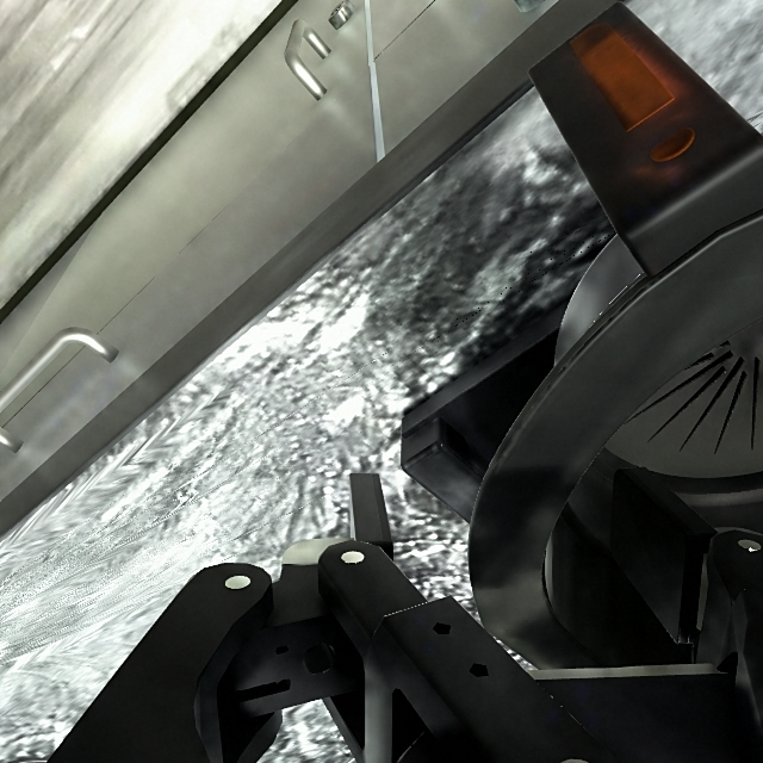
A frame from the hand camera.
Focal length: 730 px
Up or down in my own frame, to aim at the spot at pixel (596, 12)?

Up

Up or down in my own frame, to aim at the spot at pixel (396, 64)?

Up

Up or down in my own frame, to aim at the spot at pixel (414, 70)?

Up

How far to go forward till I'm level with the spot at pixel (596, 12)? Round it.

Roughly 2 in

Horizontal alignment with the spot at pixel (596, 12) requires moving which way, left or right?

Right

